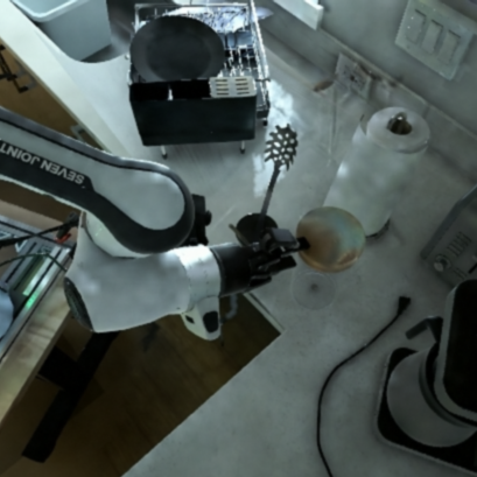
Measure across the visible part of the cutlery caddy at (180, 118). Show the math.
Real size ≈ 26.7 cm
Edge pixels: (135, 122), (256, 113)
Apparent size = √((256 - 135)² + (122 - 113)²) = 121 px
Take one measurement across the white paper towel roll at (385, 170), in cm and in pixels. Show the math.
Real size ≈ 13.2 cm
Edge pixels: (346, 151), (408, 182)
Apparent size = √((408 - 346)² + (182 - 151)²) = 69 px
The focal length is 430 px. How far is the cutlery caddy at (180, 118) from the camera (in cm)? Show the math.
Depth = focal length · real size / apparent size = 430 · 26.7 / 121 = 94.9 cm
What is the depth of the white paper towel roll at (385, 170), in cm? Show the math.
Depth = focal length · real size / apparent size = 430 · 13.2 / 69 = 82.3 cm
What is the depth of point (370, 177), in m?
0.82
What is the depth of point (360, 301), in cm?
91.5
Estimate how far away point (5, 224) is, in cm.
112.4
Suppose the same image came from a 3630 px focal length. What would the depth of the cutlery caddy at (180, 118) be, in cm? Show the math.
Depth = focal length · real size / apparent size = 3630 · 26.7 / 121 = 801.0 cm
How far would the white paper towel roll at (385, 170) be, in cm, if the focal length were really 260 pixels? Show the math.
Depth = focal length · real size / apparent size = 260 · 13.2 / 69 = 49.7 cm
